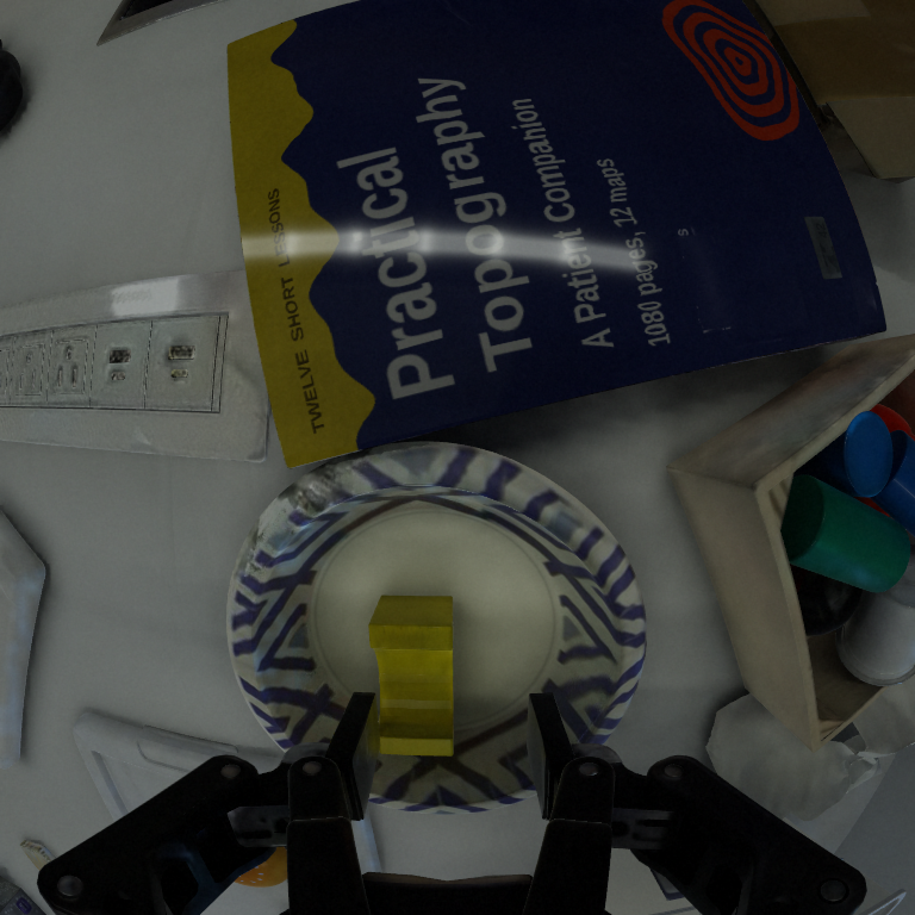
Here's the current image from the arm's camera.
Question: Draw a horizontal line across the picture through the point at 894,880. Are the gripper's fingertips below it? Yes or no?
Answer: no

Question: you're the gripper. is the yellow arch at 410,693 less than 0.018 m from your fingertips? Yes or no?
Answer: no

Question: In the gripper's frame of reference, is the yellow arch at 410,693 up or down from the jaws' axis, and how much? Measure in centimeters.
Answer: 1.2 cm down

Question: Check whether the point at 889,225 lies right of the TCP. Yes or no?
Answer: yes

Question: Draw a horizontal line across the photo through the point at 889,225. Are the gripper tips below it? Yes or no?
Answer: yes

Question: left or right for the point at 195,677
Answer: left

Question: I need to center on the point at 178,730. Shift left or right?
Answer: left

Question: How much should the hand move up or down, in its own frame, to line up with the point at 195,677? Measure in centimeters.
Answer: 2.9 cm down

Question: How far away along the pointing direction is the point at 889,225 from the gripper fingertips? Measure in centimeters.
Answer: approximately 4.0 cm

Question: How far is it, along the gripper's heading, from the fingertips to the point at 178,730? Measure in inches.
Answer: approximately 2.2 in

